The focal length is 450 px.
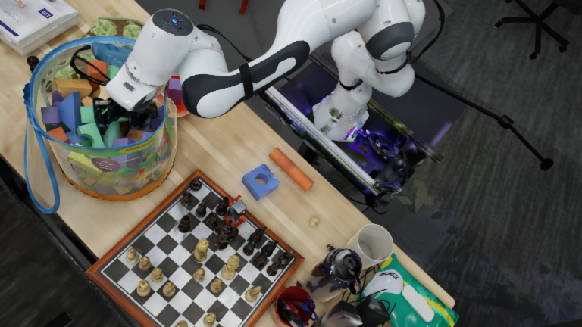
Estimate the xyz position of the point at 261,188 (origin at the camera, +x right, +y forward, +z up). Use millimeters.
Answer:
(-81, 1219, -67)

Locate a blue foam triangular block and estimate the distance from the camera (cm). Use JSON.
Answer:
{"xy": [73, 110], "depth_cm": 98.5}

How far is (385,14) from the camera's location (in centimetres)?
90.7

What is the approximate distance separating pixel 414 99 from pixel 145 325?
4.134 ft

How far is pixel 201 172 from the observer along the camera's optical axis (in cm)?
121.2

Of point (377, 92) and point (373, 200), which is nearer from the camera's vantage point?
point (373, 200)

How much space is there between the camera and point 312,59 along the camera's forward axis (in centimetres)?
169.2

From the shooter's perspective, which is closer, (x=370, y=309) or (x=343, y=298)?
(x=370, y=309)

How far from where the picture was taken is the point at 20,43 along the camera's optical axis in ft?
3.940

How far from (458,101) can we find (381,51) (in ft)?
3.337

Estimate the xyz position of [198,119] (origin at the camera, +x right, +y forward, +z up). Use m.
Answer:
(-0.267, 1.306, 0.129)

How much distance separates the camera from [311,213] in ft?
4.155

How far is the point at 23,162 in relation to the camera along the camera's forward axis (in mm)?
1115

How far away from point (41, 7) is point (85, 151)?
0.622 meters

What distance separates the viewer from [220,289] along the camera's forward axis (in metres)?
1.076

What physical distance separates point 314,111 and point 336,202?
1.304 feet

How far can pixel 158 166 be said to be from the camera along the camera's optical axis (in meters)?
1.086

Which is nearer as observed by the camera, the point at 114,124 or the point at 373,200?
the point at 114,124
